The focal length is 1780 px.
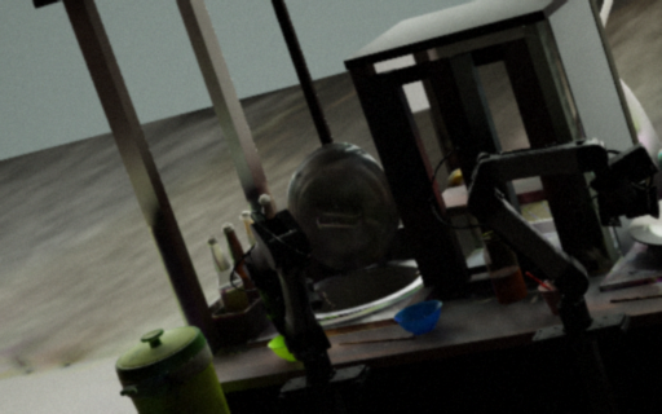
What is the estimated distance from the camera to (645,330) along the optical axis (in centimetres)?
406.8

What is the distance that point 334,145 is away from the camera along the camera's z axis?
15.887ft

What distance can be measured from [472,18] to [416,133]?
30.8 cm

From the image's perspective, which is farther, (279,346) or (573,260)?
(279,346)

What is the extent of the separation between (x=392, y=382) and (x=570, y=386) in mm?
466

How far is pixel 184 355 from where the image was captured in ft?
13.81

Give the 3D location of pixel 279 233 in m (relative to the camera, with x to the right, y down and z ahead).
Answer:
(-0.113, 0.059, 3.950)

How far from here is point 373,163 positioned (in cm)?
479.0

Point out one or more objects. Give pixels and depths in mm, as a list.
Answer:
- blue bowl [424, 324]: 4197 mm

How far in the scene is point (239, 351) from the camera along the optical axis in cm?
459.9

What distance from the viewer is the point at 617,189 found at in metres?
3.71

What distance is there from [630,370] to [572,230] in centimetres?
35.8

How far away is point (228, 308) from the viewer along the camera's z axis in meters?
4.64

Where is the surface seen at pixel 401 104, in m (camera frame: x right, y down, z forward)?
(0.170, -0.248, 4.283)

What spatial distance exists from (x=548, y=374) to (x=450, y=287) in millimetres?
358

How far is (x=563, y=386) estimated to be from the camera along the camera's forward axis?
421.3 cm

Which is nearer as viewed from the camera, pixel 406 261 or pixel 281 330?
pixel 281 330

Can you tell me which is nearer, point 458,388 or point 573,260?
point 573,260
